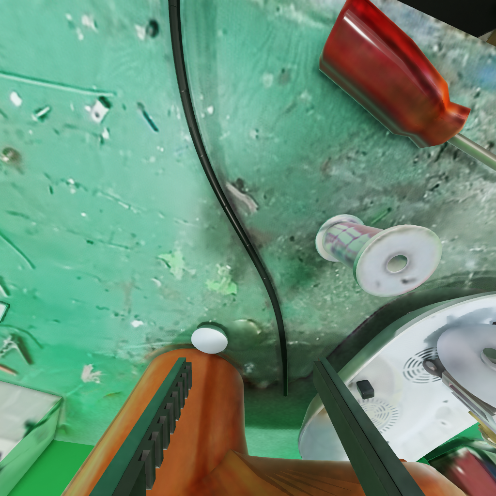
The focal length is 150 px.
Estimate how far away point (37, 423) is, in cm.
19.7
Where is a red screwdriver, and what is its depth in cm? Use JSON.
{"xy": [356, 51], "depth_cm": 7.4}
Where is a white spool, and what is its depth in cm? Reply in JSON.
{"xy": [393, 255], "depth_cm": 7.4}
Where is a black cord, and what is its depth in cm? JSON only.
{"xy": [177, 21], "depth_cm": 8.3}
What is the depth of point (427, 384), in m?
0.17
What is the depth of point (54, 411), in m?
0.22
